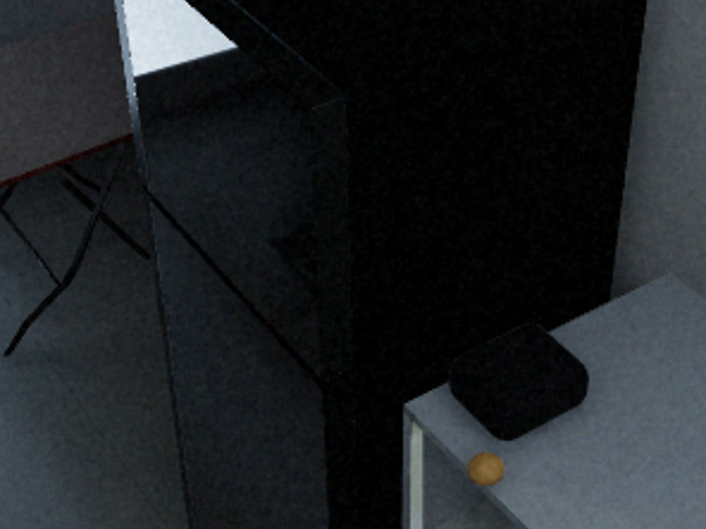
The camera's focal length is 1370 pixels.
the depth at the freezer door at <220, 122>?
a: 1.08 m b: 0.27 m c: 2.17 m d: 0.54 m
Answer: c
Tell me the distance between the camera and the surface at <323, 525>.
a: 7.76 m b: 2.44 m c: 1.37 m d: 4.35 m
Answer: b
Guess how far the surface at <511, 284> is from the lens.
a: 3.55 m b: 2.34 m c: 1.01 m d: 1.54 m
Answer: b
